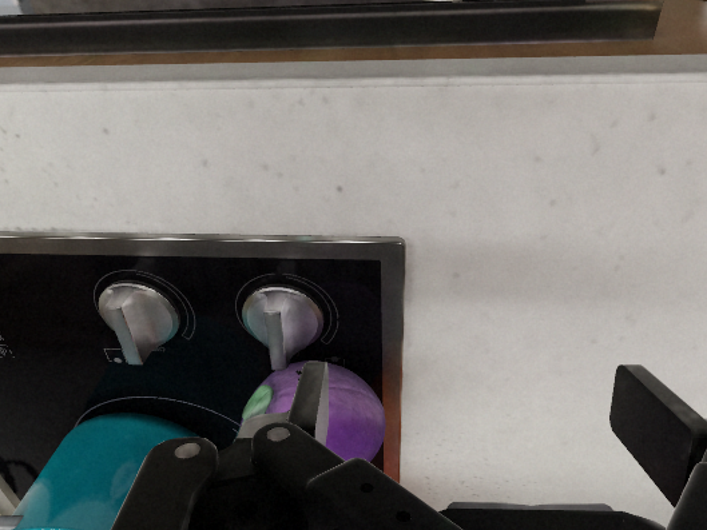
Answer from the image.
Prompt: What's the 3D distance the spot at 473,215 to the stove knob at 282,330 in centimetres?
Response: ~10.1 cm.

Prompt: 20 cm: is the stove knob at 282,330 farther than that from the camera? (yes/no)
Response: Yes.

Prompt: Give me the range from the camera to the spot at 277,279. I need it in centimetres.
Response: ~25.1 cm.

